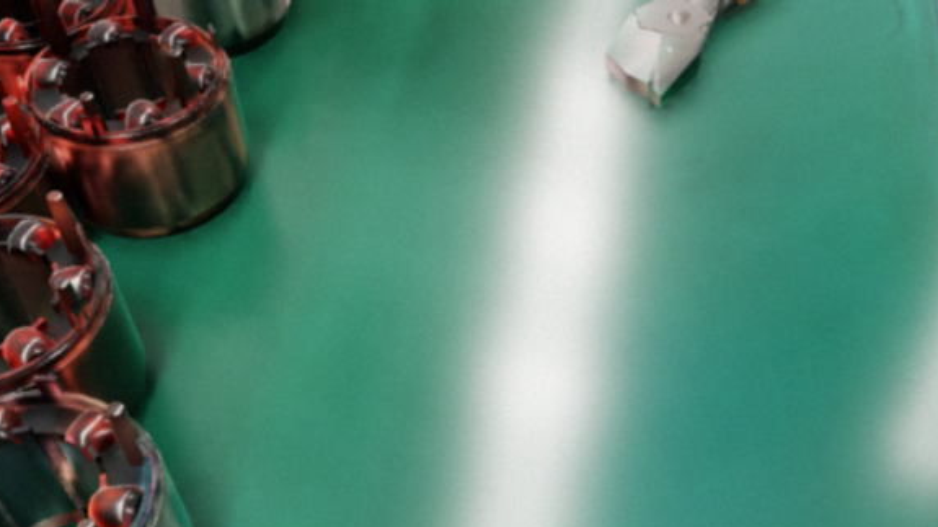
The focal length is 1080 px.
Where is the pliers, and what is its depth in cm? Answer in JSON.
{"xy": [643, 61], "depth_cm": 30.0}
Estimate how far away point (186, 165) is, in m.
0.255
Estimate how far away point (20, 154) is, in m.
0.243
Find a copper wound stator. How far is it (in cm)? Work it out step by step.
Pixel: (170, 90)
Edges: (109, 18), (164, 236)
Apparent size = sqrt((164 - 109)^2 + (236 - 18)^2) = 225 px
Actual size ≈ 5.5 cm
Depth = focal length * actual size / apparent size = 1080 * 5.5 / 225 = 26.4 cm
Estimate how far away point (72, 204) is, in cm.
25.6
